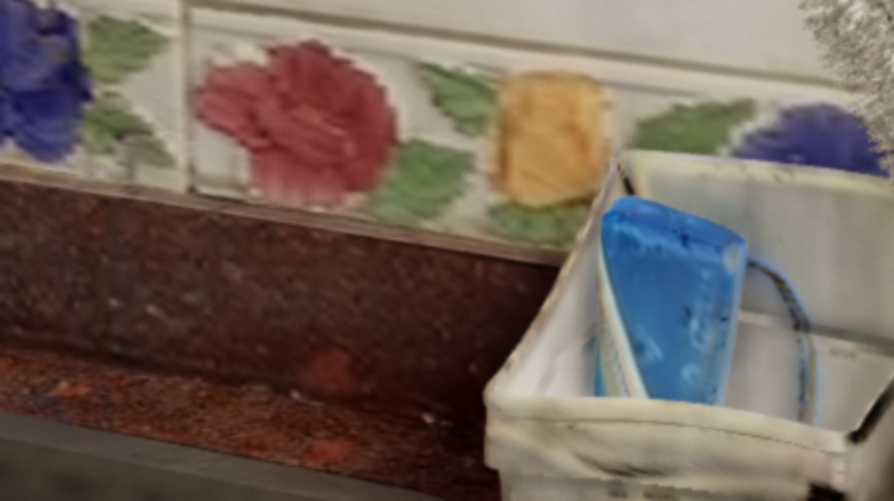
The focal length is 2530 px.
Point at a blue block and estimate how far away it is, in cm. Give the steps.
Pixel: (676, 306)
Edges: (597, 294), (738, 306)
Size in pixels = sqrt((738 - 597)^2 + (306 - 294)^2) = 142 px
Actual size ≈ 5.1 cm
Distance = focal length * actual size / size in pixels = 2530 * 5.1 / 142 = 90.9 cm
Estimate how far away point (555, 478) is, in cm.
83.3
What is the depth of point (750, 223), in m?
0.923
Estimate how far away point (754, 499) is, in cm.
80.9
